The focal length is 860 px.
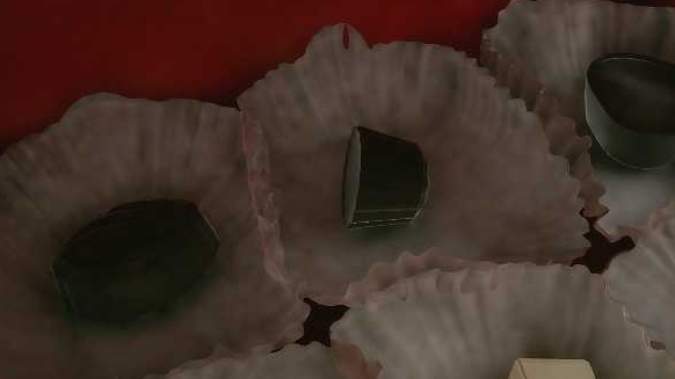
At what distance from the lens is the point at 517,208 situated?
21.3 centimetres

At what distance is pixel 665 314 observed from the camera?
0.19 meters

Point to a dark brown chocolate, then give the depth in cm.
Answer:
(125, 269), 18.6 cm

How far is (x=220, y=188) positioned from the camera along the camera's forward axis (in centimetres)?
22.2

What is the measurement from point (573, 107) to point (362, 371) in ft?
0.39

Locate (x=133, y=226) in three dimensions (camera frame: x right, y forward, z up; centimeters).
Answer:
(-4.5, 19.0, -0.8)

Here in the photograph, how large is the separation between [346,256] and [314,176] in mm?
29

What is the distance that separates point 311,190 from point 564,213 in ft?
0.21

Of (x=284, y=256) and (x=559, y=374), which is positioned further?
(x=284, y=256)

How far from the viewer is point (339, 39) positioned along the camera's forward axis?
22.9cm

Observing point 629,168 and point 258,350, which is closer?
point 258,350

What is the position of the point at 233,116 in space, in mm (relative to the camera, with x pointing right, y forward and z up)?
(-27, 223, 19)

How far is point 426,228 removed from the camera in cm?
21.4

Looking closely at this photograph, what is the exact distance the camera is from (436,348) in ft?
0.61

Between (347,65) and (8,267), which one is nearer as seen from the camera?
(8,267)

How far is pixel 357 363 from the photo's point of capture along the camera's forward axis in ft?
0.54

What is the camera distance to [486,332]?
0.19 meters

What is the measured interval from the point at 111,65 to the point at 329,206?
64 millimetres
